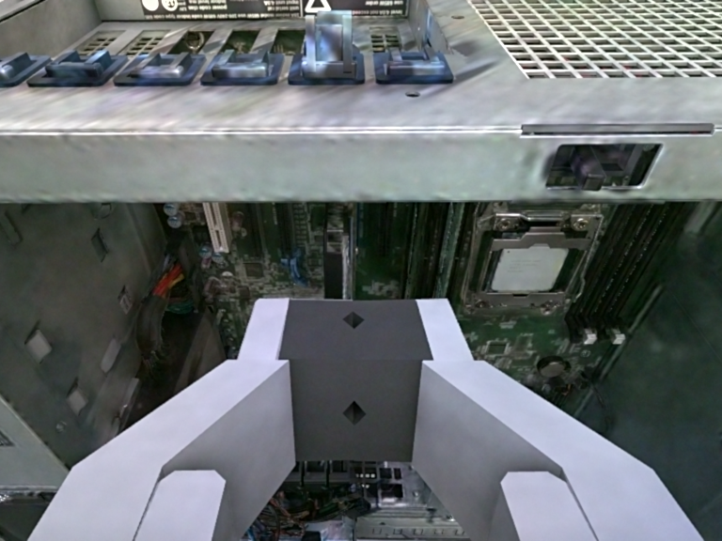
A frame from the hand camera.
Between the silver cpu chip seen at x=529, y=278 and point x=583, y=391, the object deeper in the scene is point x=583, y=391.
Taking depth into account, the silver cpu chip seen at x=529, y=278 and the green memory stick seen at x=444, y=278 are 7 cm apart.
Looking at point x=613, y=162 and the green memory stick seen at x=444, y=278, the camera sits closer to point x=613, y=162.
